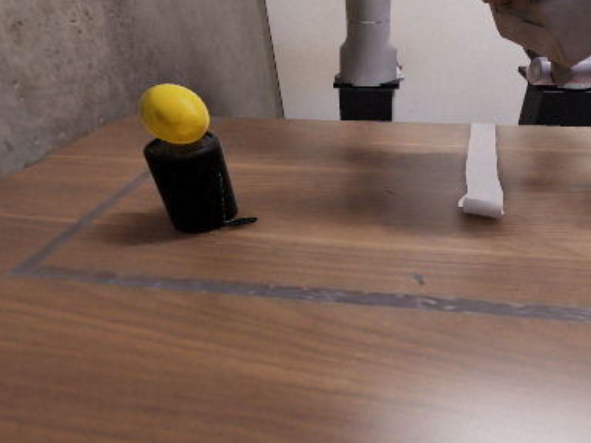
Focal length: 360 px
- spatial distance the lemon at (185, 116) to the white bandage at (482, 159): 423 millimetres
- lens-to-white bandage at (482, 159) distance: 518 millimetres
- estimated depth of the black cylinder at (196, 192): 421 millimetres
